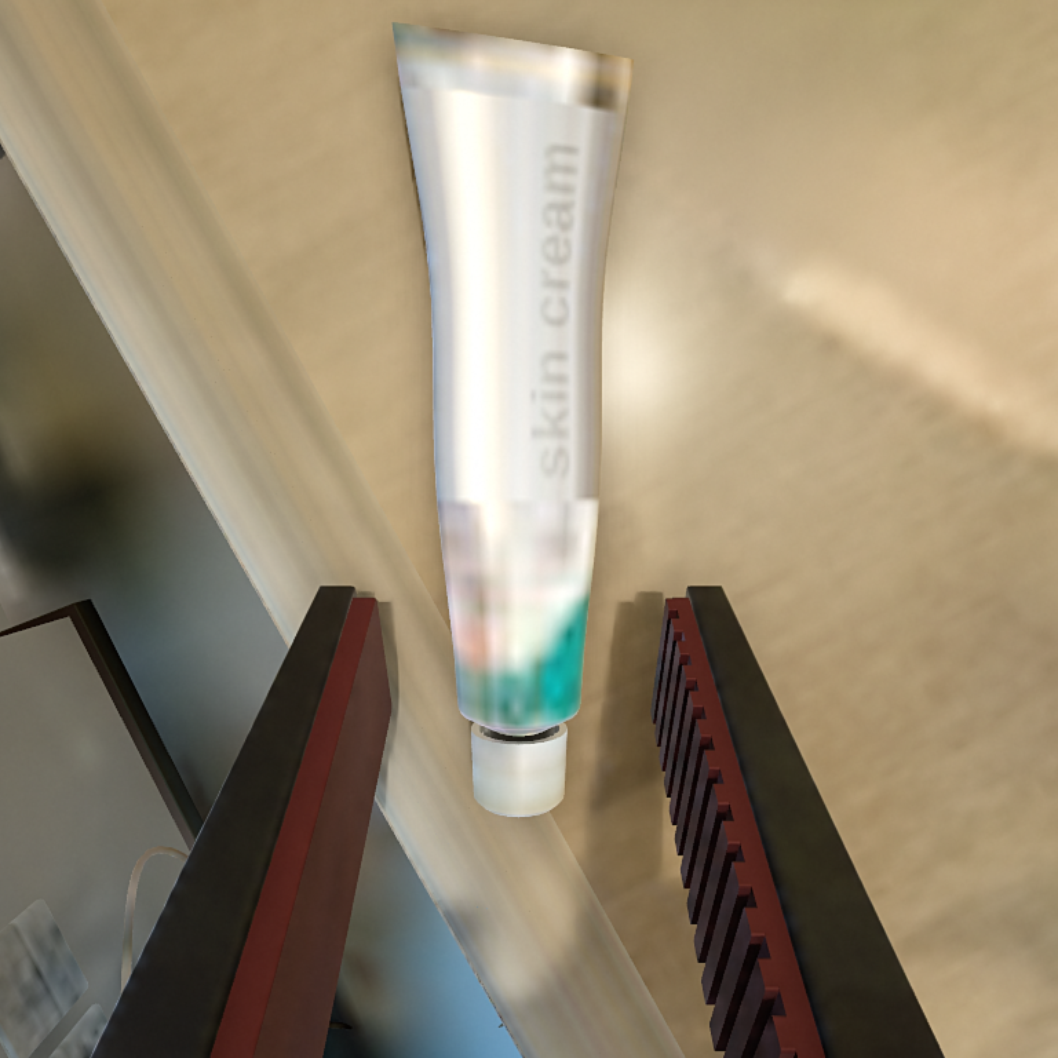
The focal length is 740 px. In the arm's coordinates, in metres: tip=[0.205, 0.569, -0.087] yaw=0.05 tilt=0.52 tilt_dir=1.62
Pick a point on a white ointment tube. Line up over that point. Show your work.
White ointment tube: pixel (526, 177)
Going straight down, the gripper lands at: (521, 651)
Gap right in the picture ~ 0.001 m
Gap up in the picture ~ 0.071 m
Picture right, in the arm's axes = (cos(yaw), sin(yaw)) = (cos(0.05), sin(0.05)) = (0.999, 0.050)
Picture up, in the arm's axes = (-sin(yaw), cos(yaw)) = (-0.050, 0.999)
Move = gap right * picture right + gap up * picture up = 0.001 * (0.999, 0.050) + 0.071 * (-0.050, 0.999) = (-0.003, 0.071) m
Target = tip + move = (0.205, 0.569) + (-0.003, 0.071) = (0.202, 0.640) m
Length of the move = sqrt((-0.003)**2 + 0.071**2) = 0.071 m
Lined up already (within 0.02 m)? 0.071 >= 0.02, so no
